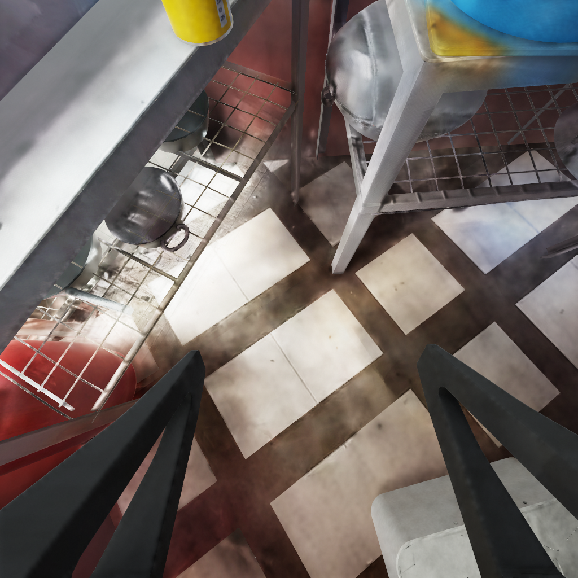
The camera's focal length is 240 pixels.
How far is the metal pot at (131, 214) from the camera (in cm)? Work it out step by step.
Real span ~ 15.4 cm
Edges: (134, 244), (179, 186)
Apparent span = sqrt((179 - 134)**2 + (244 - 186)**2) = 73 px
Depth = focal length * real span / apparent span = 240 * 15.4 / 73 = 50.6 cm
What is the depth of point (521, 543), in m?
0.07
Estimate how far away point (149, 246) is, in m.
0.49
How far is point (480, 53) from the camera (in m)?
0.25
